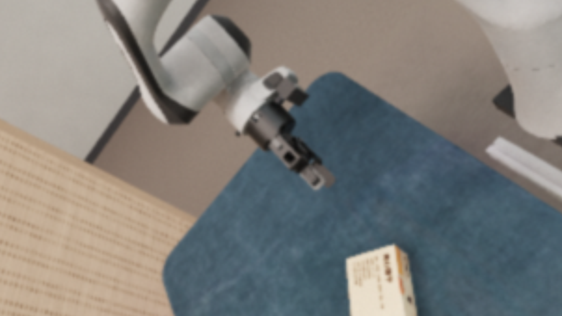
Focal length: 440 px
Pixel (495, 222) sits 670 millimeters from the camera.
Checking pixel (179, 103) against pixel (183, 309), the farther from the camera turns out to be pixel (183, 309).
The distance from the camera to pixel (187, 54) is 656 millimeters.
The z-distance from the camera to pixel (378, 210) is 812 millimeters.
The z-distance from the camera to pixel (369, 290) is 682 millimeters.
Looking through the camera, pixel (555, 134) is about 658 millimeters away.
The segment joining pixel (187, 54) and pixel (378, 210) has a length of 429 millimeters.
